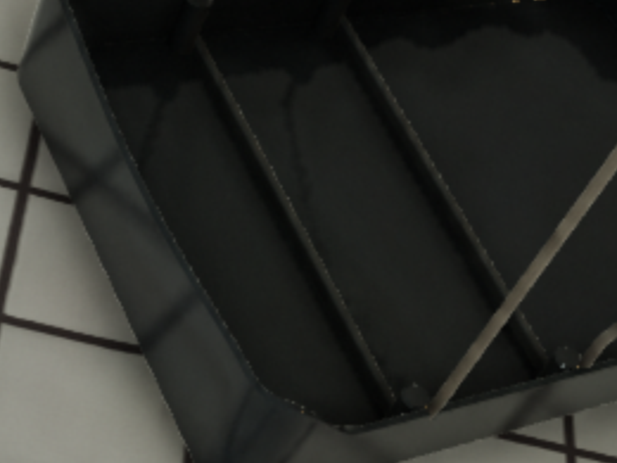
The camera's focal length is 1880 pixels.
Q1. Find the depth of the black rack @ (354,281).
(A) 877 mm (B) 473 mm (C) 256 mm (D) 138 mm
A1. B

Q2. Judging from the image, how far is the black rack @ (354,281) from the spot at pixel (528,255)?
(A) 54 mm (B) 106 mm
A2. A

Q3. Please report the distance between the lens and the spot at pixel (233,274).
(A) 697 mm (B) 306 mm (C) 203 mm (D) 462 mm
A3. D

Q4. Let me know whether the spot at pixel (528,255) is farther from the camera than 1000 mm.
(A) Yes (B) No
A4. B

